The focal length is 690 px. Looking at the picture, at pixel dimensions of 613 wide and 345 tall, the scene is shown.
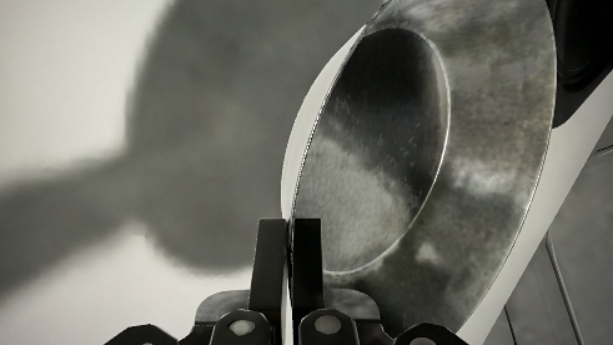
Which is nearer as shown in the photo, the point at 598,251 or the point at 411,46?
the point at 411,46

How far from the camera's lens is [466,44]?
234 mm

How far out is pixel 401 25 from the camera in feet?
0.714

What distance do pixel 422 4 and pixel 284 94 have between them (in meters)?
0.077

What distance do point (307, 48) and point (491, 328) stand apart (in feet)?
1.245

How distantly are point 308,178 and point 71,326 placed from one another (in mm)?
98

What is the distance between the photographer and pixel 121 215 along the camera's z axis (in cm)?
23.1

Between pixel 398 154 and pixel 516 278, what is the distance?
0.370 m

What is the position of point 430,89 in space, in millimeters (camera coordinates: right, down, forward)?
(43, -29, 240)

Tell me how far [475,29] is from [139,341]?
0.151 meters

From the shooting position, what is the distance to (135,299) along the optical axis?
0.823 ft

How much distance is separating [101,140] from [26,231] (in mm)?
35

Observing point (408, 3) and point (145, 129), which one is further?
point (145, 129)

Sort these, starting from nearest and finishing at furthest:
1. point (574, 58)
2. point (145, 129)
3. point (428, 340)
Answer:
point (428, 340)
point (145, 129)
point (574, 58)

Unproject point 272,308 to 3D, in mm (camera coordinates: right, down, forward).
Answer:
(-7, 29, 148)

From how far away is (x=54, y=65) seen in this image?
192 mm

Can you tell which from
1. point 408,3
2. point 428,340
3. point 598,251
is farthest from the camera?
point 598,251

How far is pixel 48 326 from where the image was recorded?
0.741 feet

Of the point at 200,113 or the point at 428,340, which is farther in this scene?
the point at 200,113

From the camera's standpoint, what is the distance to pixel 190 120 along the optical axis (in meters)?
0.238

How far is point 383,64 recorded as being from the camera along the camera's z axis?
218 millimetres

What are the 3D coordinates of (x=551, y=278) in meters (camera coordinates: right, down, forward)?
(0.199, 0.086, 0.563)

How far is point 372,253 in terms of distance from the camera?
245mm
